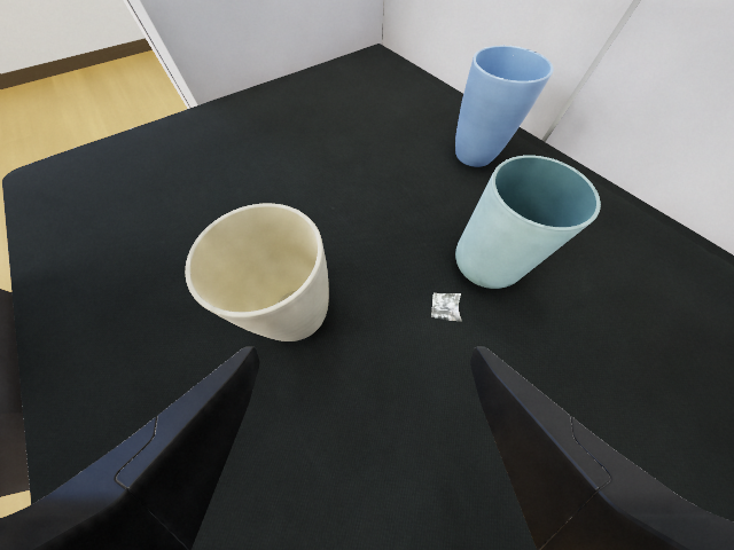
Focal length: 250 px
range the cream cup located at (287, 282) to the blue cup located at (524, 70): 34.6 cm
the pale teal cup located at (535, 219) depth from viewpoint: 22.7 cm
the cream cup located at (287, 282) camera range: 24.0 cm
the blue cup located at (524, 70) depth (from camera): 28.2 cm
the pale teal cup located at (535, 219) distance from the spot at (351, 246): 17.6 cm
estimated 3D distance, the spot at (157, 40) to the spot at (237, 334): 44.1 cm
